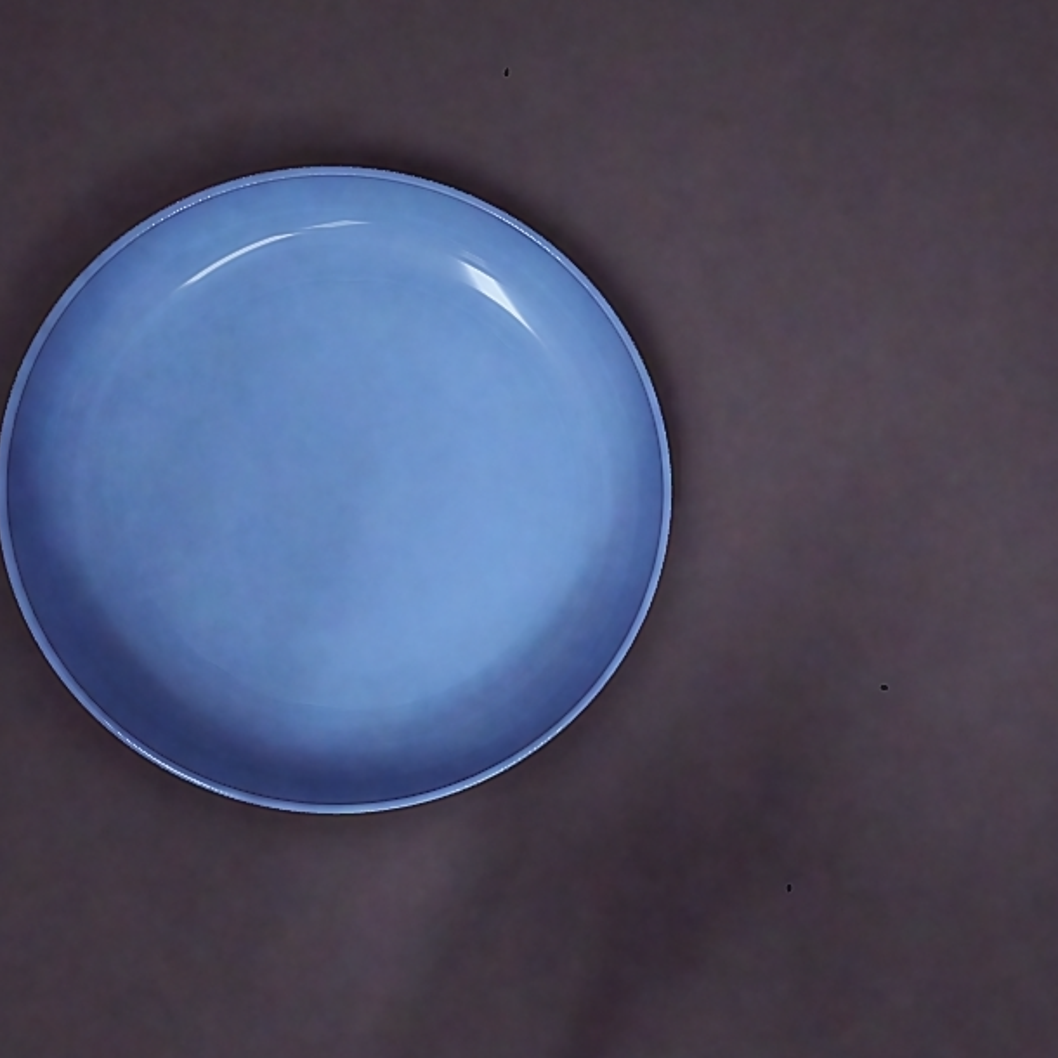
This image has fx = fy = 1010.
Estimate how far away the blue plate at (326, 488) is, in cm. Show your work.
True size: about 20.0 cm
Edges: (333, 166), (333, 813)
Apparent size = 813 - 166 = 647 px
Distance = focal length * true size / apparent size = 1010 * 20.0 / 647 = 31.2 cm
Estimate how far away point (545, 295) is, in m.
0.341
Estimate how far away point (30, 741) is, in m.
0.306
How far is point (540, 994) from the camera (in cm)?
33.7
